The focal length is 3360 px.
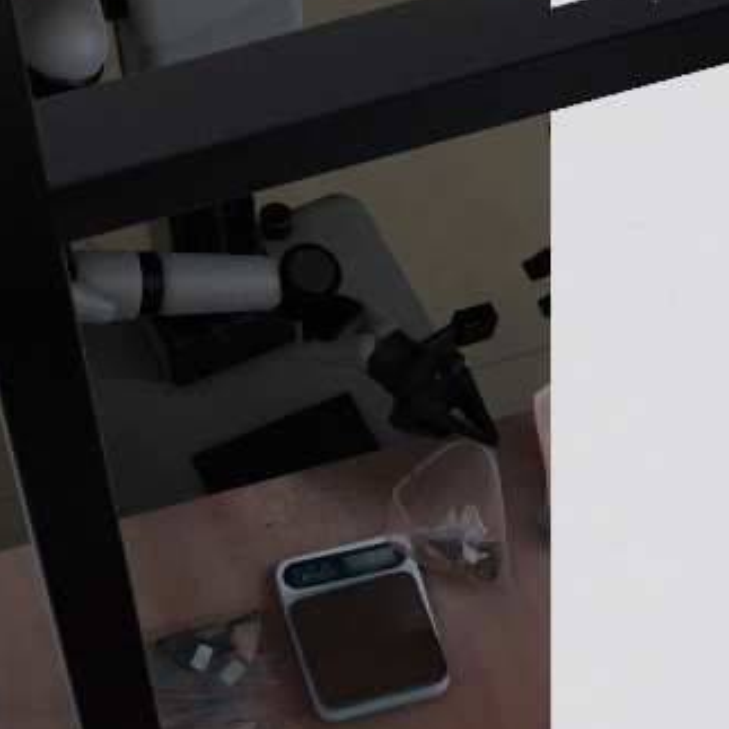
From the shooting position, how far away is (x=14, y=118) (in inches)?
63.00

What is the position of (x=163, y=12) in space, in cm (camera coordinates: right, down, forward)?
(-18.7, -32.8, 312.0)

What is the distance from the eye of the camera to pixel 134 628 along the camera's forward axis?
201.8cm

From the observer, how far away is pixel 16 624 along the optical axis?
3.270 meters

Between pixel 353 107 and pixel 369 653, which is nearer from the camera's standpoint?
pixel 353 107

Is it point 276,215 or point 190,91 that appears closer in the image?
point 190,91

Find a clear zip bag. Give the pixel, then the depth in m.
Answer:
[436, 529], 3.210 m

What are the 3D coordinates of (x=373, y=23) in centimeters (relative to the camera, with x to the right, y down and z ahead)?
(0.5, -17.3, 170.0)

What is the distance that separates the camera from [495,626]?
324.5 centimetres

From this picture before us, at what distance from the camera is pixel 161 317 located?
151.54 inches

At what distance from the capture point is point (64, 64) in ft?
9.876

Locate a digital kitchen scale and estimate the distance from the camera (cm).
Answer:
[339,601], 323.3 cm

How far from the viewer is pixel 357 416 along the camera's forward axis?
151.77 inches

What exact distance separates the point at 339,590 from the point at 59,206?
5.271 feet

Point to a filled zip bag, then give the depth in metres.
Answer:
(213, 644), 3.200 metres

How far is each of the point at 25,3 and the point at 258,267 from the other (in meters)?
0.396

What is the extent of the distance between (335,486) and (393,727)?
27.5 centimetres

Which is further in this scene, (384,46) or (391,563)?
(391,563)

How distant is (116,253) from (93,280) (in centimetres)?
4.1

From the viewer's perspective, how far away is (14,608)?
3280 millimetres
